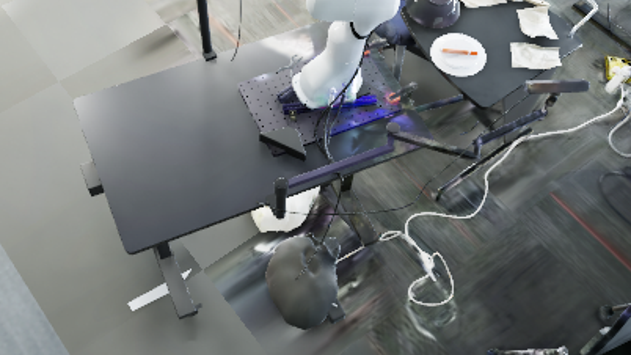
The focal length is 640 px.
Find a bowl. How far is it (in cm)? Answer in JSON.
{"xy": [440, 7], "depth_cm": 225.9}
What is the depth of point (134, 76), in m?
3.09
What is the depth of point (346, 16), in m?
1.76
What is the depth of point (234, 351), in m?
2.49
